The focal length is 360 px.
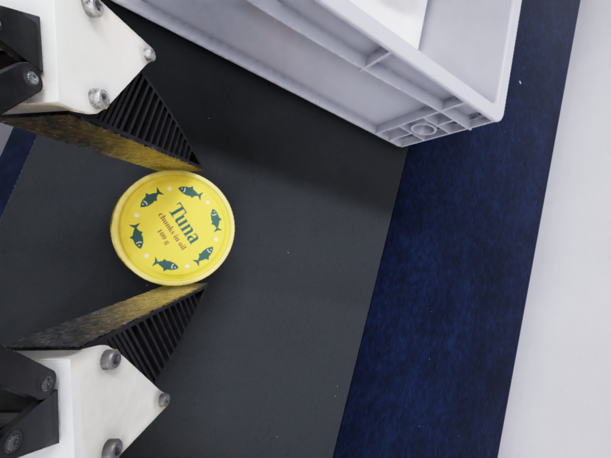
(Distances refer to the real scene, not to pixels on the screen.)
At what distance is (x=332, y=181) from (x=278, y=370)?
179 millimetres

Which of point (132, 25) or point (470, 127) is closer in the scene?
point (132, 25)

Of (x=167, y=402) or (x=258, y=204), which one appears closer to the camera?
(x=167, y=402)

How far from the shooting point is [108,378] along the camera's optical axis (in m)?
0.124

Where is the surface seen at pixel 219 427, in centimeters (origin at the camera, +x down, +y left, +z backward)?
(16.0, 6.9, -28.8)

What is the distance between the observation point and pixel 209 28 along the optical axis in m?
0.266

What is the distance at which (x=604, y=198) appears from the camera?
495mm

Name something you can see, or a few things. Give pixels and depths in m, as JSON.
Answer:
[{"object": "round yellow can", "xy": [166, 213], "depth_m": 0.218}]

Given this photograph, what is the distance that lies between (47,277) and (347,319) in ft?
0.808

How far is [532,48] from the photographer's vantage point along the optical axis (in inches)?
20.04

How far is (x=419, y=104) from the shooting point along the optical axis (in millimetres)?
303

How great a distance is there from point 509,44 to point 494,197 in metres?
0.218

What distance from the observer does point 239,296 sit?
297mm

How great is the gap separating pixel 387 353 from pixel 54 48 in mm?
364

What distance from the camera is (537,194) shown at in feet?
1.683

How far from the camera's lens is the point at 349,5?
0.697ft

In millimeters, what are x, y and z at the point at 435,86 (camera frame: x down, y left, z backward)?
(-109, -99, -273)

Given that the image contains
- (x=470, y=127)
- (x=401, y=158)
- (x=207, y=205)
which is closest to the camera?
(x=207, y=205)
